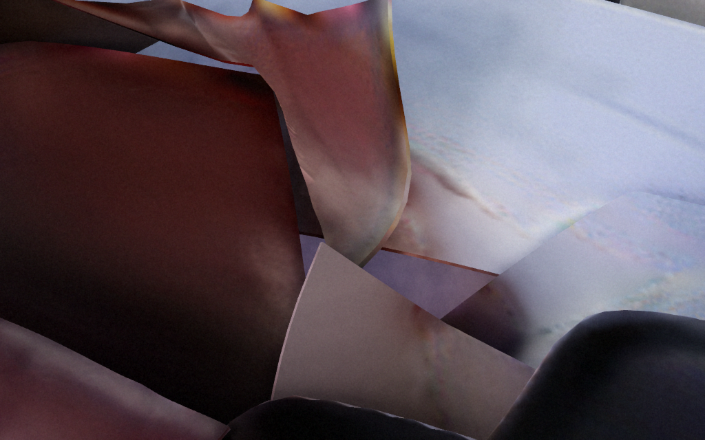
(1) Along the viewing direction, how far away is point (385, 387)?
Solution: About 29.5 centimetres.
(2) In the actual world, point (670, 160) is how far from point (401, 405)?
Solution: About 11.8 centimetres.
(3) Along the viewing direction, how far away is point (569, 220)?
Solution: About 35.6 centimetres.
